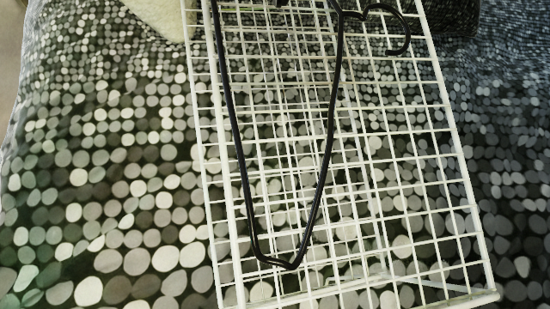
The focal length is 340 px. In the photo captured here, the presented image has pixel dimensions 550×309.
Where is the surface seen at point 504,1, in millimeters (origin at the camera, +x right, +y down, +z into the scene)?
(599, -400, 897)

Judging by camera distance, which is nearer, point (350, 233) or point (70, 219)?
point (70, 219)

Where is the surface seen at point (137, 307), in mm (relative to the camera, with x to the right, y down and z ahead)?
(-217, 243, 544)

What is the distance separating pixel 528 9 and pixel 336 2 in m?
0.85

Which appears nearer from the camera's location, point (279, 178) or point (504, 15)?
point (279, 178)

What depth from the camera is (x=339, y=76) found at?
1.080 ft

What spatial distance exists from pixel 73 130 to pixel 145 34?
0.763ft

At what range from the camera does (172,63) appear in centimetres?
66.4

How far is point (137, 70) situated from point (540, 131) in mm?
909

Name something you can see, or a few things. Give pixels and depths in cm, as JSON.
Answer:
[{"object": "white wire shelf rack", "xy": [208, 210], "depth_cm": 46.1}, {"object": "black hanger", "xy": [326, 162], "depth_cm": 29.2}]

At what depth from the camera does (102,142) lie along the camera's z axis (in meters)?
0.60

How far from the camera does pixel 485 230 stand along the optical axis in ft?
2.32

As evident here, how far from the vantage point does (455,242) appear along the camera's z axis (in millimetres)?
684

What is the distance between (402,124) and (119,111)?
0.57 meters

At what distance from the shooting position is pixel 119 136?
1.994 ft

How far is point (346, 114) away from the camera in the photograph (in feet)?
2.39

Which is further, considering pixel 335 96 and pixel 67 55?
pixel 67 55

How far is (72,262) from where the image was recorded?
543mm
